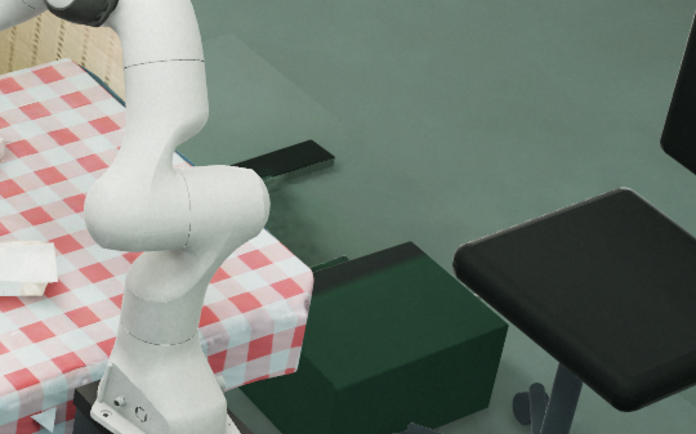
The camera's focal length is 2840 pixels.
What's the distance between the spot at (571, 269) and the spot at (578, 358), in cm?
around 22 centimeters
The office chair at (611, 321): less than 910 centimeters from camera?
yes
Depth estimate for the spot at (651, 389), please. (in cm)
around 468 centimeters
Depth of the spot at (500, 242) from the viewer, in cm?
around 492 centimeters
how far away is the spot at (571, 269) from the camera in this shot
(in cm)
around 489 centimeters
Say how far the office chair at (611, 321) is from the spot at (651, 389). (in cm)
around 16 centimeters
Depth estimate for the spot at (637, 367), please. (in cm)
around 469 centimeters
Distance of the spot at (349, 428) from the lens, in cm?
around 508 centimeters
